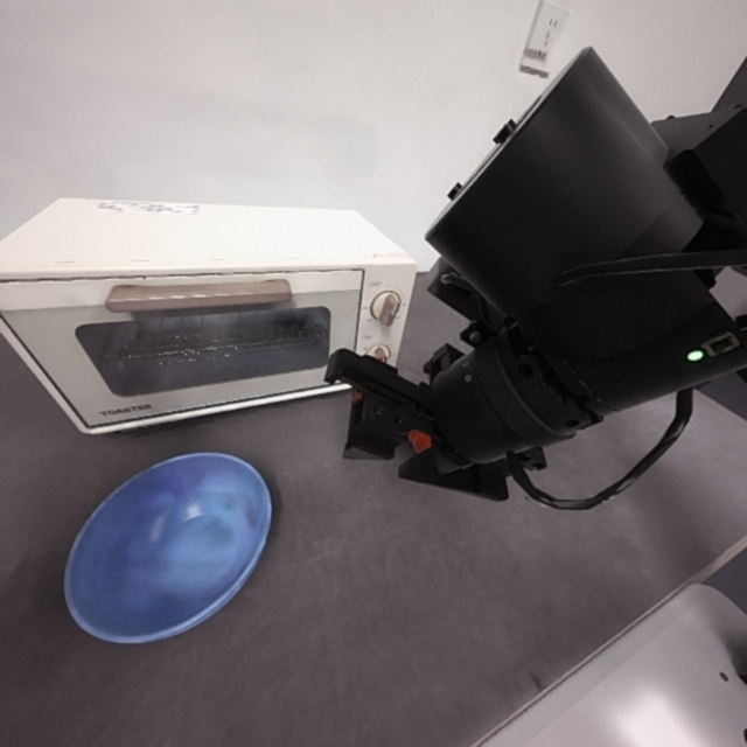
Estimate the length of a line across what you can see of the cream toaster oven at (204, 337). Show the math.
Actual size ≈ 26.1 cm
Endpoints: (201, 418), (211, 204)
Size in pixels = √((211 − 201)² + (418 − 204)²) = 214 px
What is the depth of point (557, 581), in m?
0.29
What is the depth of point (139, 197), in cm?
54.4
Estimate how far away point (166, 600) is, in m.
0.24
